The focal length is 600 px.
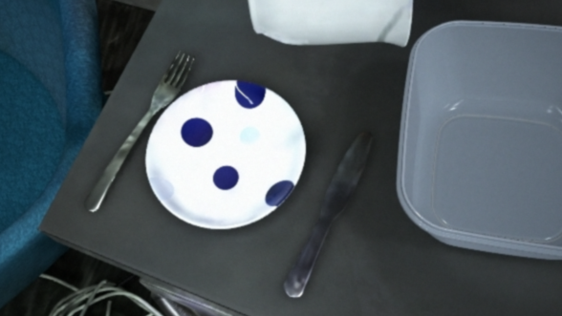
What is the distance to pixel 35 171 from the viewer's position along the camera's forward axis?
40.67 inches

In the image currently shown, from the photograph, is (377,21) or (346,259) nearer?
(377,21)

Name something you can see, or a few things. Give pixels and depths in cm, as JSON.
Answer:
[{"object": "polka dot plate", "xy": [232, 177], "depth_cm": 51.9}, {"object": "metal knife", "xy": [335, 194], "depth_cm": 50.6}]

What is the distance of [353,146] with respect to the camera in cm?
52.2

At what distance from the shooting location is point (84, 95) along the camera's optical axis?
28.77 inches

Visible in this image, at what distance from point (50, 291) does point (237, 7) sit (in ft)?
3.43

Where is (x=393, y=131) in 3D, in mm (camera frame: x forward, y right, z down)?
(528, 98, -23)

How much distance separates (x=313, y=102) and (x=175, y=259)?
0.19 meters

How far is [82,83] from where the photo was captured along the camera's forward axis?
0.72 m

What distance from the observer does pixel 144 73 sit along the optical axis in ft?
1.89

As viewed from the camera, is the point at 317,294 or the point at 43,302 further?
the point at 43,302

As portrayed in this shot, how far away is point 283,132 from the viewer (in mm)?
525

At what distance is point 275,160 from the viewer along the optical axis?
1.701ft

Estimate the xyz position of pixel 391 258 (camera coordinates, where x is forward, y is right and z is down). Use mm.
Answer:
(483, 88, 81)

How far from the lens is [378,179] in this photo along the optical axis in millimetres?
511

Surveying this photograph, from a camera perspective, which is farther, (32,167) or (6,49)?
(6,49)

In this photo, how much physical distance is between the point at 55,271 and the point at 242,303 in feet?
3.51

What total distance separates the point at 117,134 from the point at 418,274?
0.29 metres
